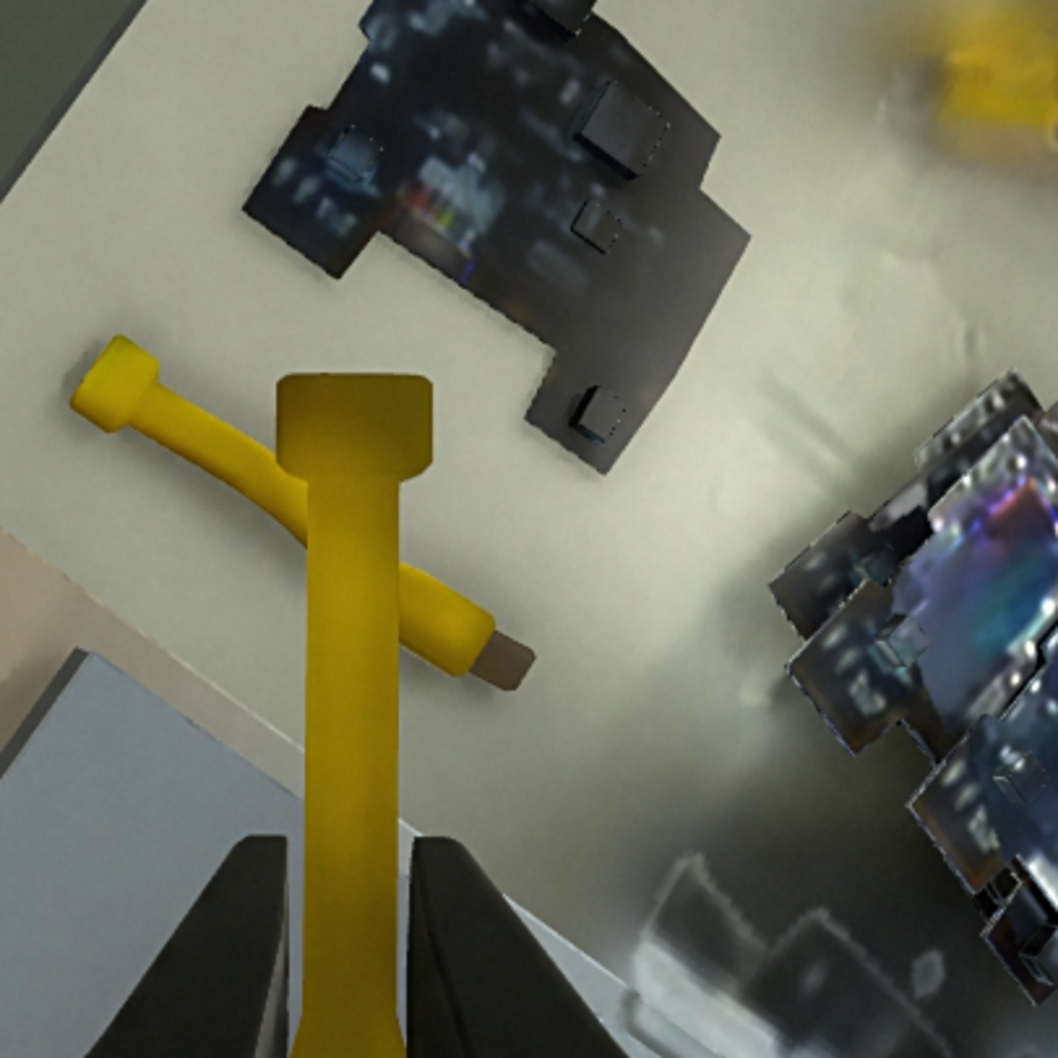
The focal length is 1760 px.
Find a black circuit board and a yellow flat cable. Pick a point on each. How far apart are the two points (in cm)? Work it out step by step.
Black circuit board: pixel (506, 181), depth ~ 22.7 cm
Yellow flat cable: pixel (321, 428), depth ~ 11.9 cm
Difference across the image ~ 4.4 cm
Depth difference = 22.7 - 11.9 = 10.8 cm
Distance = sqrt(difference across the image**2 + depth difference**2) = sqrt(4.4**2 + 10.8**2) = 11.7 cm
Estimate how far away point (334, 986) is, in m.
0.116
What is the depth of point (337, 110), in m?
0.221
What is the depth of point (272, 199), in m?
0.218
